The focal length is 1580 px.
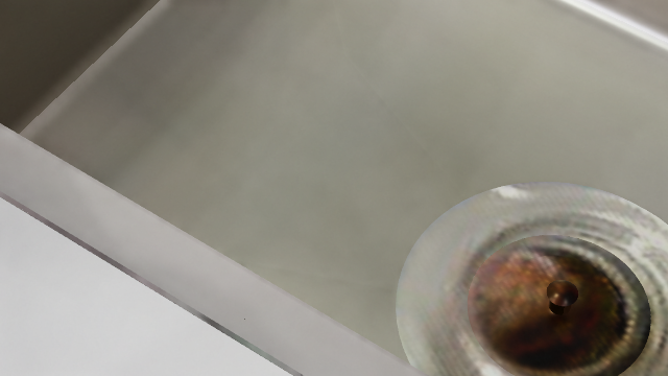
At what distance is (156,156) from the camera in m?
0.76

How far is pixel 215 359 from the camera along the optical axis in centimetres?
43.5

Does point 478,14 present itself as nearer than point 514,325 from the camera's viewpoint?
No

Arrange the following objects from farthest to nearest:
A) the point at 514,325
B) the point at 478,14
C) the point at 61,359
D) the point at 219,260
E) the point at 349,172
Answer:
the point at 478,14 → the point at 349,172 → the point at 514,325 → the point at 219,260 → the point at 61,359

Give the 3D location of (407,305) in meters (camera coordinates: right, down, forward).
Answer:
(0.033, 0.053, 0.708)

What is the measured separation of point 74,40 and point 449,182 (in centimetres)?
19.3

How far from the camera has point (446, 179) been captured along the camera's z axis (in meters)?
0.75

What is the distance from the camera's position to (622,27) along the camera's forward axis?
0.80m

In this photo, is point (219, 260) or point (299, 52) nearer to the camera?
point (219, 260)

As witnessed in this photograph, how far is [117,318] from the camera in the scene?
0.44m

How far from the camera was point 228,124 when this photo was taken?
77.0 centimetres

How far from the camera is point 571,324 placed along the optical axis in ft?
2.30

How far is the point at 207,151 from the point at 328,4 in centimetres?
11.3

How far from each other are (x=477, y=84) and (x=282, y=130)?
101 millimetres

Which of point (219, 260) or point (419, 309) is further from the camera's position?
point (419, 309)

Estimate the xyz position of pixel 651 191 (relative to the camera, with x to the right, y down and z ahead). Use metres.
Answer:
(0.150, 0.002, 0.748)

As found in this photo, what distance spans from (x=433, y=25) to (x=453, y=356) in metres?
0.20

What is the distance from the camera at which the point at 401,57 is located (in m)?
0.80

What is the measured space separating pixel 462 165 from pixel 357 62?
8.3 cm

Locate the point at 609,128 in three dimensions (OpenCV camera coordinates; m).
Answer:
(0.134, -0.029, 0.769)

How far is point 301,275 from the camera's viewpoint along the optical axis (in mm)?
719

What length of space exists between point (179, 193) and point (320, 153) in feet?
0.23

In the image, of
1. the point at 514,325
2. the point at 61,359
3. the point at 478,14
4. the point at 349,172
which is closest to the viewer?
the point at 61,359
